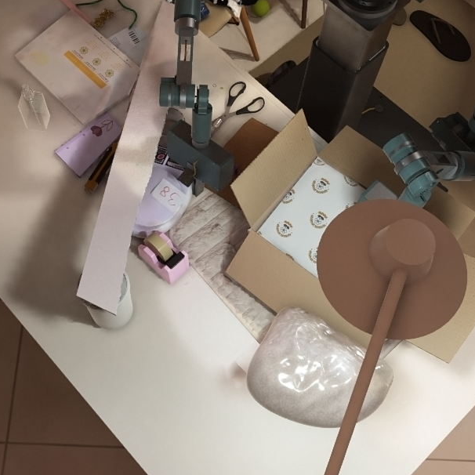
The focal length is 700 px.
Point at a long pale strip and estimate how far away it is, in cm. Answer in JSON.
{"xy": [92, 289], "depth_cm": 131.3}
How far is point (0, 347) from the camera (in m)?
2.225
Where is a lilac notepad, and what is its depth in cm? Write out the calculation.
Location: (99, 142)
Edge pixels: (67, 165), (113, 119)
Size in the image = √((113 - 67)² + (165 - 119)²) = 65 px
True size ≈ 15.9 cm
Distance = focal length × true size / size in the image = 700 × 15.9 / 65 = 171.2 cm
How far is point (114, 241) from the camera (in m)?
1.378
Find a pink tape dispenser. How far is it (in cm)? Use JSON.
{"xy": [171, 270], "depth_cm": 144.9}
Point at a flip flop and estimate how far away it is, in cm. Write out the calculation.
Location: (447, 38)
Edge pixels: (418, 10), (468, 60)
Size in the image = √((468 - 418)² + (60 - 10)²) = 71 px
True size ≈ 28.2 cm
Distance = focal length × true size / size in the image = 700 × 28.2 / 71 = 278.0 cm
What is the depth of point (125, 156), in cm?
150.1
